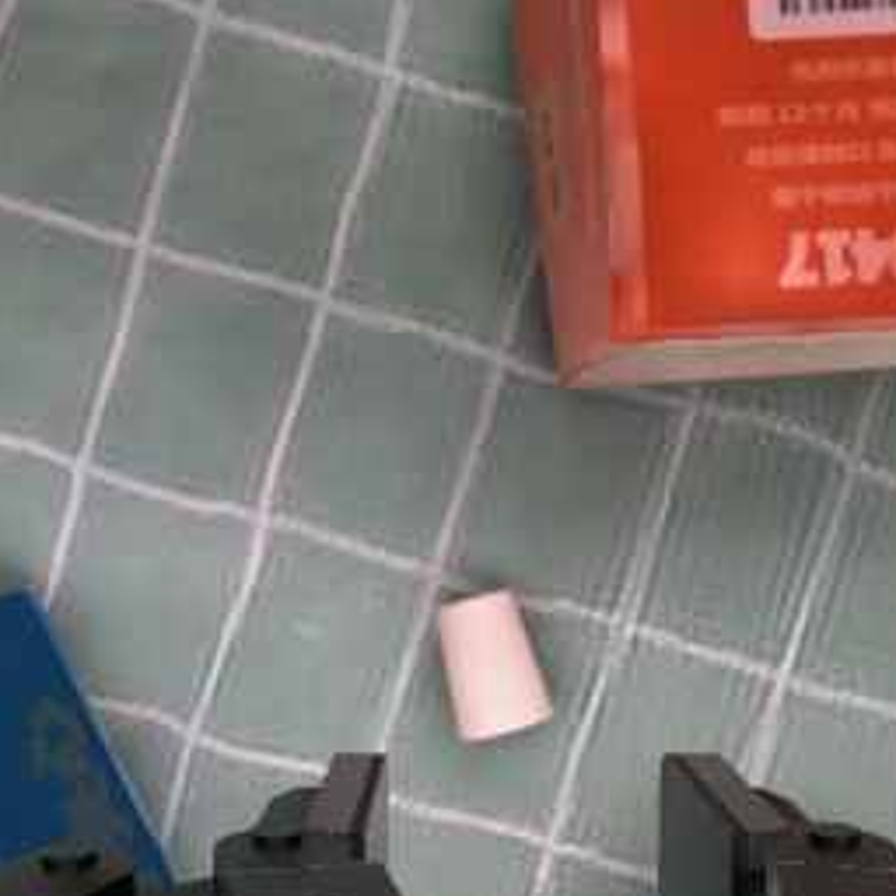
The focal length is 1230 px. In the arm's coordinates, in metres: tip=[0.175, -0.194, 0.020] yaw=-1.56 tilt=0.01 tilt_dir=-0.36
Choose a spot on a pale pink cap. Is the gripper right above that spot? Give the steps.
Pale pink cap: pixel (470, 645)
Spot straight below the gripper: (495, 712)
Offset right in the image ≈ -0.005 m
Offset up in the image ≈ 0.013 m
Image right, in the arm's axes = (cos(yaw), sin(yaw)) = (cos(-1.56), sin(-1.56)) = (0.011, -1.000)
Image up, in the arm's axes = (-sin(yaw), cos(yaw)) = (1.000, 0.011)
Move = offset right × image right + offset up × image up = -0.005 × (0.011, -1.000) + 0.013 × (1.000, 0.011) = (0.013, 0.005) m
Goal = tip + move = (0.175, -0.194) + (0.013, 0.005) = (0.188, -0.189) m
Length of the move = √(0.013² + 0.005²) = 0.014 m
Lined up (within 0.02 m)? 0.014 < 0.02, so yes
